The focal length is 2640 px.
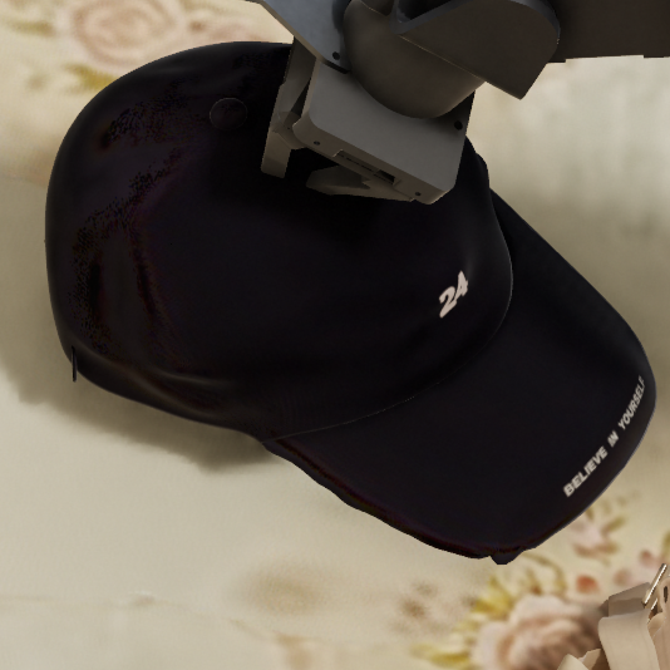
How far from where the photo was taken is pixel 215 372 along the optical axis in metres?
1.088

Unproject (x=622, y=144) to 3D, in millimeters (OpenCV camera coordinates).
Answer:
(140, -92, 1281)

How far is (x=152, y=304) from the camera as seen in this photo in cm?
107.2

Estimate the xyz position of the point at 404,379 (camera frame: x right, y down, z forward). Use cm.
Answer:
(2.9, 1.9, 110.3)

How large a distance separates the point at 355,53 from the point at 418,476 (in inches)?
8.18

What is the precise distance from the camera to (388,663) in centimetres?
114.3

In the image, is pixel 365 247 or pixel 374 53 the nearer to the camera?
pixel 374 53

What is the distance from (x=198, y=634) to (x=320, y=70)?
0.281 m

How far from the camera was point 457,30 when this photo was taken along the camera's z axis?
36.72 inches

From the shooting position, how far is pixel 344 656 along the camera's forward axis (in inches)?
44.98

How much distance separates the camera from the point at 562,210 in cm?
126.1

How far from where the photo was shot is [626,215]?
4.141ft

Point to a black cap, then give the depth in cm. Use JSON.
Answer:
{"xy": [318, 345], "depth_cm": 108.1}

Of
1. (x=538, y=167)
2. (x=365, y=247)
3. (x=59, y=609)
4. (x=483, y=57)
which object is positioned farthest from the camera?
(x=538, y=167)

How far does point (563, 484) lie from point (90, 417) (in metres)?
0.221

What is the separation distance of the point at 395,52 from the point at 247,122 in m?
0.118

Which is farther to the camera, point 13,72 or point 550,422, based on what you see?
point 13,72

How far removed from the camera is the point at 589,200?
1.264 metres
